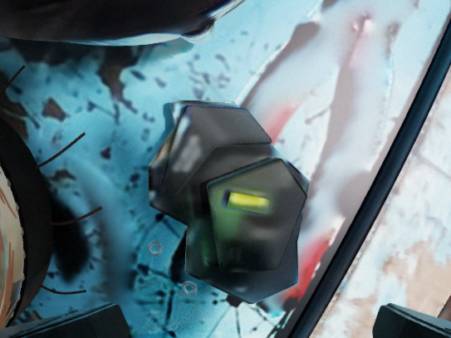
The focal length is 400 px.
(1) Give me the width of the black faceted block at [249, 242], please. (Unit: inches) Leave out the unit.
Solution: 2
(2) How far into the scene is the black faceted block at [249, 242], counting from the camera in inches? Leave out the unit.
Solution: 6
